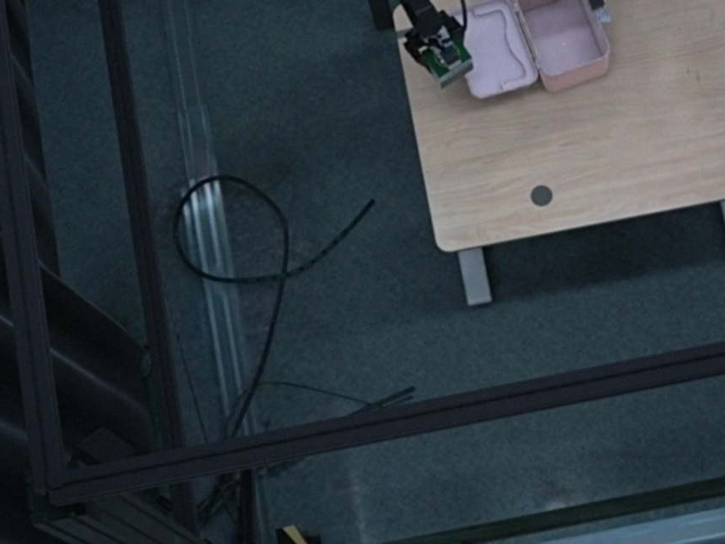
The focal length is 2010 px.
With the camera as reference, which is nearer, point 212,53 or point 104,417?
point 104,417

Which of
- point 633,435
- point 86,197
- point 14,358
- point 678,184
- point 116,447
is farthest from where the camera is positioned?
point 86,197

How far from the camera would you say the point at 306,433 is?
9.423 feet

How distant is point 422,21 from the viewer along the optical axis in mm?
4091

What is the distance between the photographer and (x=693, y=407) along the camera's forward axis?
491.0 centimetres

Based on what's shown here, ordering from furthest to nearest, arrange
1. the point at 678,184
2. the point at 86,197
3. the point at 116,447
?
the point at 86,197, the point at 678,184, the point at 116,447

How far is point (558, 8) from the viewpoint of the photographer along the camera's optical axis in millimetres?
4564

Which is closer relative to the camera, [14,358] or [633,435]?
[14,358]

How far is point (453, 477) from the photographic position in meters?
4.934

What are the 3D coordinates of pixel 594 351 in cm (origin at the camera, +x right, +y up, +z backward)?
(57.5, -19.7, -497.2)

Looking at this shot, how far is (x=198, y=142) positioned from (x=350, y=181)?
16.22 inches

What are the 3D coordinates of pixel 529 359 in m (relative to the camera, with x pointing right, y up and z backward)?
(0.416, -0.217, -4.986)

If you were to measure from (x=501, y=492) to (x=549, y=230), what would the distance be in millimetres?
791

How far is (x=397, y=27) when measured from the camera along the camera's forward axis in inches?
181.12

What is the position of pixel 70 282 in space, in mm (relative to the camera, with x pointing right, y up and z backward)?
(-753, -27, -5172)

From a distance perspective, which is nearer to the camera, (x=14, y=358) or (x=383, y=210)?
(x=14, y=358)

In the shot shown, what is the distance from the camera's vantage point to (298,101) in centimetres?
522.6

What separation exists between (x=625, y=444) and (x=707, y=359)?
82.40 inches

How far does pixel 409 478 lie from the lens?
494.5 centimetres

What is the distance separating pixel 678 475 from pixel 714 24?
3.648 feet

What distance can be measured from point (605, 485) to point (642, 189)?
0.833 meters

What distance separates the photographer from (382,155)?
203.26 inches

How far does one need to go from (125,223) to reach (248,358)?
0.492 metres
